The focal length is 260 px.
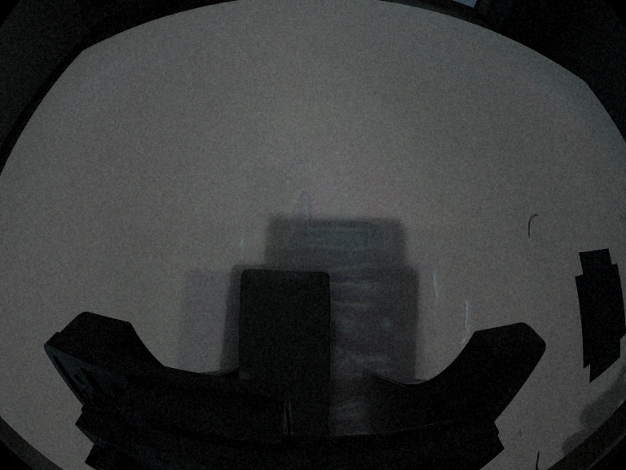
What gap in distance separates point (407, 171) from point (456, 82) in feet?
0.63

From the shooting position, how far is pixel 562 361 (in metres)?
0.14

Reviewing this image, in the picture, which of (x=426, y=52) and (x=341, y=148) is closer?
(x=341, y=148)

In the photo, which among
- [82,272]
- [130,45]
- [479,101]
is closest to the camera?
[82,272]

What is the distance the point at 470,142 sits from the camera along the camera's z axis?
22.3 cm

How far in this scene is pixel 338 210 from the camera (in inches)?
7.53

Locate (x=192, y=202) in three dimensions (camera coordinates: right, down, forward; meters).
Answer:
(-0.097, -0.026, 0.192)

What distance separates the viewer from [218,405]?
33 mm

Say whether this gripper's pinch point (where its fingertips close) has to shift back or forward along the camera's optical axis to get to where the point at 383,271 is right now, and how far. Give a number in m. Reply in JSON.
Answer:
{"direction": "forward", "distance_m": 0.030}

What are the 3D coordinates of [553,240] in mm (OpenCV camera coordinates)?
(248, 5, 186)

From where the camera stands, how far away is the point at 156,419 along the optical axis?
0.03 metres

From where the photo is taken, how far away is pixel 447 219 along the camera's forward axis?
0.625ft

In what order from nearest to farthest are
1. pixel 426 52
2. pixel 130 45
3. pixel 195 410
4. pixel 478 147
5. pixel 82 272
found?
1. pixel 195 410
2. pixel 82 272
3. pixel 478 147
4. pixel 426 52
5. pixel 130 45

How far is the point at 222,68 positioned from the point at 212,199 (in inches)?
7.49

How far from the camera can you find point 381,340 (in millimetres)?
158

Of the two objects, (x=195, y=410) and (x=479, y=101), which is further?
(x=479, y=101)

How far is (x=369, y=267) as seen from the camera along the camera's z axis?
17.6 centimetres

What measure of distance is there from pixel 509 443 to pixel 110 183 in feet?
1.44

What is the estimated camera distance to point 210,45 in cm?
28.6

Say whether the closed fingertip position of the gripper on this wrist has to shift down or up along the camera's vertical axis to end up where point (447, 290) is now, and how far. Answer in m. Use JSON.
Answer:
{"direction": "up", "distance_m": 0.046}

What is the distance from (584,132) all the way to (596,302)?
35.3cm

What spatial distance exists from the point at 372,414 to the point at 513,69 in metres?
0.56

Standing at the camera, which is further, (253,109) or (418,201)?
(253,109)

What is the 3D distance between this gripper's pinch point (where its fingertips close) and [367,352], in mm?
43

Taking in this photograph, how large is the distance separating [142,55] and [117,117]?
6.68 inches

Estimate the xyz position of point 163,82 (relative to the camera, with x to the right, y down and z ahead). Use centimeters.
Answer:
(-19.4, -19.8, 25.6)

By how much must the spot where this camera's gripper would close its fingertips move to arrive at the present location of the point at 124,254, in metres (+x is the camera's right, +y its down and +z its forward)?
(-0.151, -0.070, 0.030)
